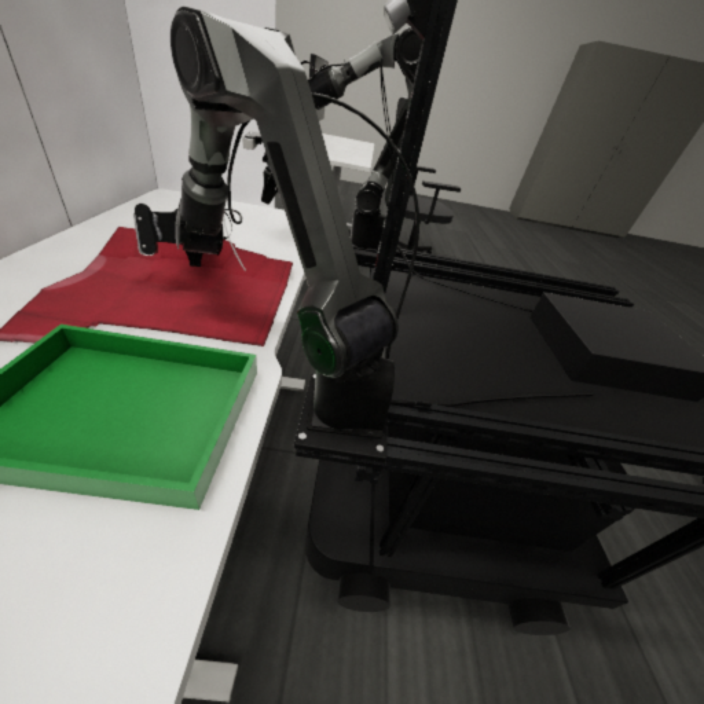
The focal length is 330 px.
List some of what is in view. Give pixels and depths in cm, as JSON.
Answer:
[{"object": "box", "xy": [72, 422], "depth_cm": 39.6}]

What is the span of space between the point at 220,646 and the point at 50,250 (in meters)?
1.008

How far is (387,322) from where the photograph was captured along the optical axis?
0.351 meters

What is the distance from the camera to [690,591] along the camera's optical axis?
42.86 inches

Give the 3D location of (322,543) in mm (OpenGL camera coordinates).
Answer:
(-77, -498, -850)

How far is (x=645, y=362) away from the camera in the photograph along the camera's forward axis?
0.585 metres

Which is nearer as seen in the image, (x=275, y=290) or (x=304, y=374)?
(x=275, y=290)

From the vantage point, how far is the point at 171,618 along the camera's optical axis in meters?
0.277

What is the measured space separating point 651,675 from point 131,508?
139.8 centimetres

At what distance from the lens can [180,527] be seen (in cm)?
33.1

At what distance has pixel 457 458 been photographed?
0.424 meters

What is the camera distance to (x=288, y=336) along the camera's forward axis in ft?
5.955

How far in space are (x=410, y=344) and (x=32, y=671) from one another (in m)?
0.584

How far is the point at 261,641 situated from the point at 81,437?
78.4 cm

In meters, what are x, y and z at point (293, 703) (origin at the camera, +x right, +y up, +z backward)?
(-0.136, -0.815, -0.759)

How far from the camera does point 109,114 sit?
86.2 centimetres

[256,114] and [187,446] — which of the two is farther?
[187,446]

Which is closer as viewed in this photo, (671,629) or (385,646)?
(385,646)
